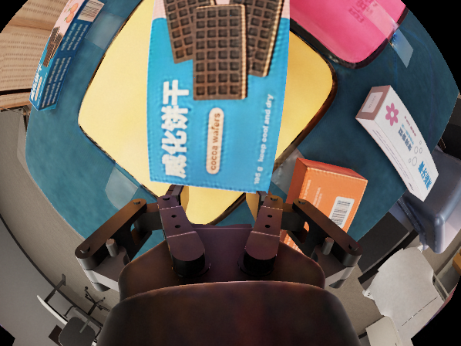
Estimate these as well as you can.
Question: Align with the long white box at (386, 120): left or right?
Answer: right

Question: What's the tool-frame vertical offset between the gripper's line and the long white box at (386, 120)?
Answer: 8.2cm up

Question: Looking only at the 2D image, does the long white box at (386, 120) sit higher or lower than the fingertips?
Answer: higher

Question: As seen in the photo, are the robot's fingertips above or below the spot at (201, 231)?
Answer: above

